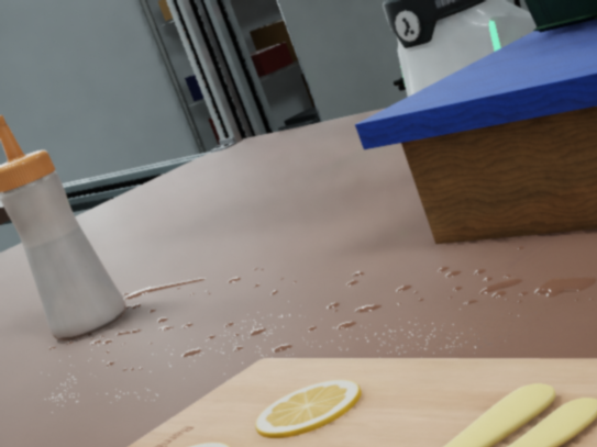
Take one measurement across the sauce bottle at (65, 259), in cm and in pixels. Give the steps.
Physical span ≈ 13.8 cm
Edge pixels: (34, 181), (94, 332)
Span in the image = √((94 - 34)² + (332 - 181)²) = 162 px
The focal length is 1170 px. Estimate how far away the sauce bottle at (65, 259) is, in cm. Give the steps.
Distance = focal length × physical span / span in the image = 1170 × 13.8 / 162 = 99.7 cm
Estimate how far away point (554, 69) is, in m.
0.779
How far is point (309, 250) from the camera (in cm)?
102.9
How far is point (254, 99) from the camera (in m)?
1.919
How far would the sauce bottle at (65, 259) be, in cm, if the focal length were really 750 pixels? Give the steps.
Distance = focal length × physical span / span in the image = 750 × 13.8 / 162 = 63.9 cm
